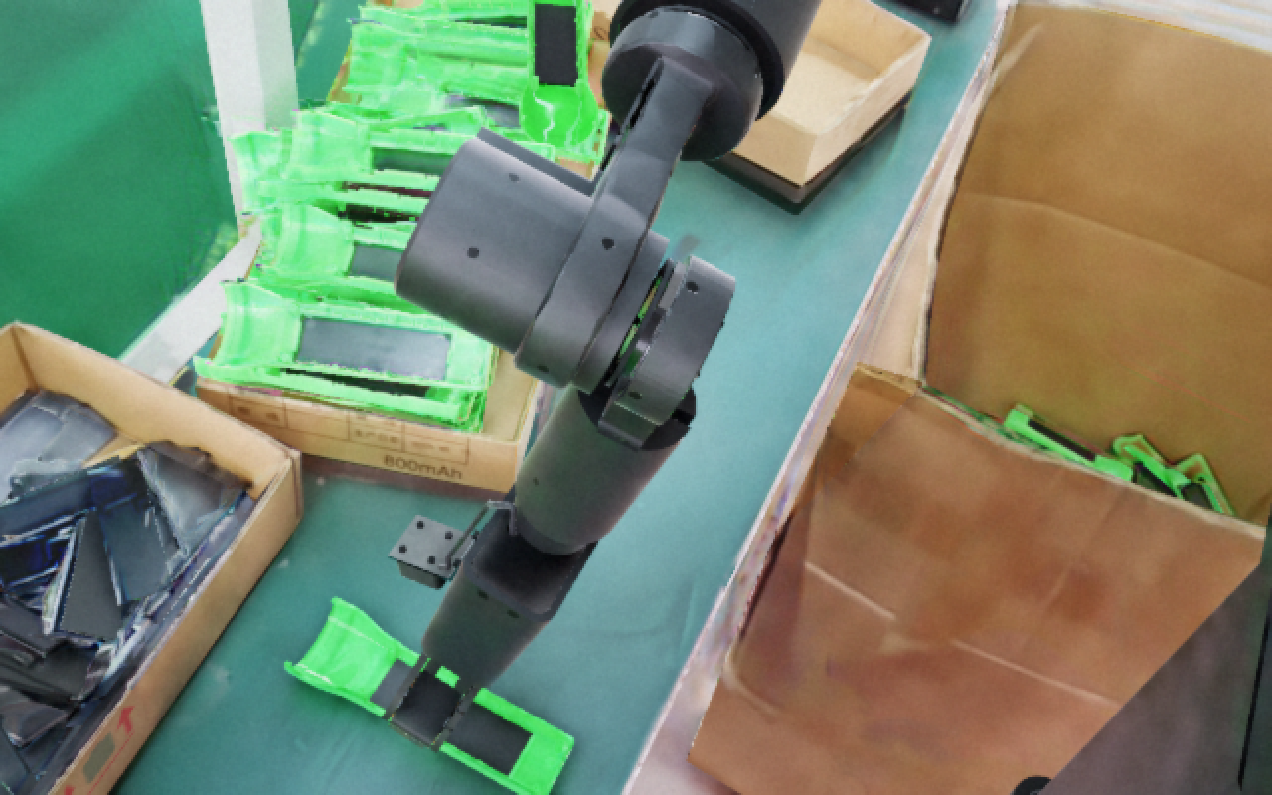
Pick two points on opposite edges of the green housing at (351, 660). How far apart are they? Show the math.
Physical size: about 4.9 cm
Edge pixels: (332, 691), (375, 622)
Apparent size = sqrt((375 - 332)^2 + (691 - 622)^2) = 81 px
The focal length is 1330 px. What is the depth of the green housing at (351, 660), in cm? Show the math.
Depth = focal length * physical size / apparent size = 1330 * 4.9 / 81 = 80.5 cm
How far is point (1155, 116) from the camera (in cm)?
132.4
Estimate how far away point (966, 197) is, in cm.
145.2
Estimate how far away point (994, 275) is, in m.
1.525
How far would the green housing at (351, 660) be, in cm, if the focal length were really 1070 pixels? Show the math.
Depth = focal length * physical size / apparent size = 1070 * 4.9 / 81 = 64.7 cm
